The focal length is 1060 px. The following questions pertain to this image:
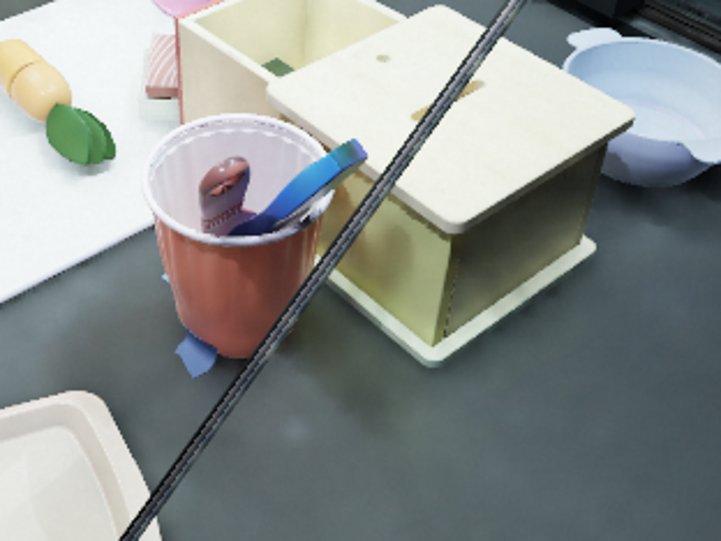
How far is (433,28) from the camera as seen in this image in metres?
0.656

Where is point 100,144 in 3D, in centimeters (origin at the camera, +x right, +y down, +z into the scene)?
(-17.4, -8.4, 68.9)

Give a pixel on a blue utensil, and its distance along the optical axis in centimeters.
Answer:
(283, 211), 50.6 centimeters

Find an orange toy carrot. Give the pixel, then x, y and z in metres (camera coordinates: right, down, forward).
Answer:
(79, 126), at (-0.188, -0.096, 0.687)

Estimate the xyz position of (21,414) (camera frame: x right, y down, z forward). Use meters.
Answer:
(-0.177, 0.075, 0.550)

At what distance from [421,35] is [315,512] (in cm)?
29.1

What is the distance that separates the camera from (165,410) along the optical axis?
0.574 metres

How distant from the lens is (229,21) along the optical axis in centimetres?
69.8

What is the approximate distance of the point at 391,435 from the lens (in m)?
0.576

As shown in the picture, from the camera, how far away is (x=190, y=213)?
60.3 cm

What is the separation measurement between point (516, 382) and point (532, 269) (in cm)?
7.6

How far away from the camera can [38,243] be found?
2.119 ft

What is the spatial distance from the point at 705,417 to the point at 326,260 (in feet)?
1.770

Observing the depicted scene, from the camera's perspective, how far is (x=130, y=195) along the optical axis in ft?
2.244

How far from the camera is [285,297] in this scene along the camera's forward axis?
56.5cm
